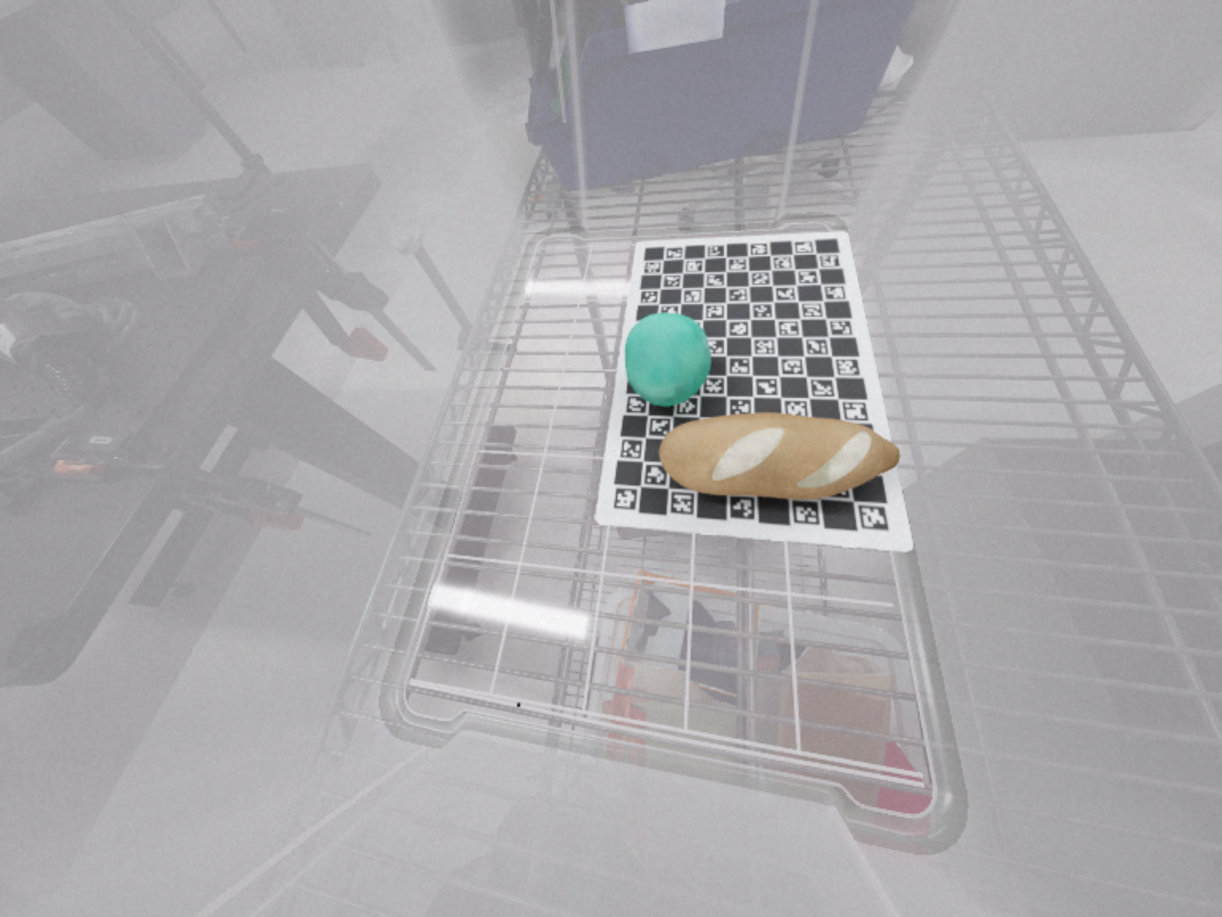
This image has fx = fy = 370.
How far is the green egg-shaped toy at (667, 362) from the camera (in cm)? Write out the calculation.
True size ≈ 6.4 cm
Edges: (667, 312), (667, 407)
Apparent size = 407 − 312 = 95 px
Distance from the camera = focal length × true size ÷ apparent size = 370 × 6.4 ÷ 95 = 24.9 cm
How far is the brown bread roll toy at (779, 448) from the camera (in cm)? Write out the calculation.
True size ≈ 5.1 cm
Edges: (779, 412), (779, 498)
Apparent size = 498 − 412 = 86 px
Distance from the camera = focal length × true size ÷ apparent size = 370 × 5.1 ÷ 86 = 21.9 cm
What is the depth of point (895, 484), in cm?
24.3
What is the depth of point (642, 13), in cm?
26.4
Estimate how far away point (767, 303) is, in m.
0.324
